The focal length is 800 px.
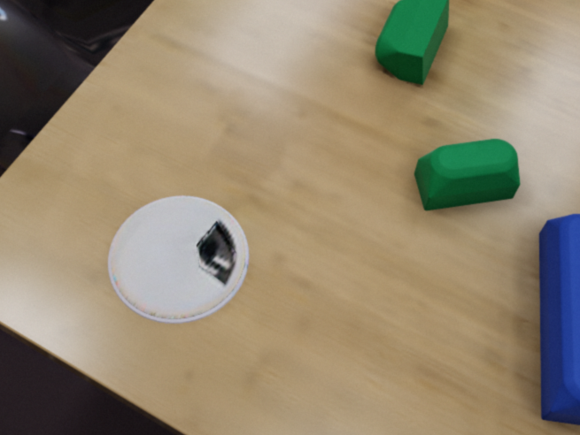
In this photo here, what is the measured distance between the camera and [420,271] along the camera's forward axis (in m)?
0.530

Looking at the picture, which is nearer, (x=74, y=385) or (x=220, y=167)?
(x=220, y=167)

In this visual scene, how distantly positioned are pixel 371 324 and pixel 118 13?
4.189 feet

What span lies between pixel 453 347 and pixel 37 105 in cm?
120.0

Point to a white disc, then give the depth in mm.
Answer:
[158,277], 524 mm

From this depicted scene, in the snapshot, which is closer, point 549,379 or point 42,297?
point 549,379

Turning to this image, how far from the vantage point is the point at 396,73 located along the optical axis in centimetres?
60.0

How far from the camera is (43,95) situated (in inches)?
59.96

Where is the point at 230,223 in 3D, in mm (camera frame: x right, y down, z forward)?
(-41, 4, 543)

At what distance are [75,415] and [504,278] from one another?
0.893 metres

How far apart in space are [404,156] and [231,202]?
0.423 ft

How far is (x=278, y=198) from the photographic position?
1.823 ft

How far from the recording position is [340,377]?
496 mm

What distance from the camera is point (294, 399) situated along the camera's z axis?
0.489 metres

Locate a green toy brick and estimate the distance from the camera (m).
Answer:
(421, 20), 0.591 m

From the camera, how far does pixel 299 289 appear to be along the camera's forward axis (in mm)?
523

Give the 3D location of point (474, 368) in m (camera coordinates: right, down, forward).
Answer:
(0.115, 0.094, 0.500)

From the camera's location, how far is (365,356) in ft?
1.648

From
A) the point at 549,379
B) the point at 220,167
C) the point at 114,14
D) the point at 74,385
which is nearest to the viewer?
the point at 549,379
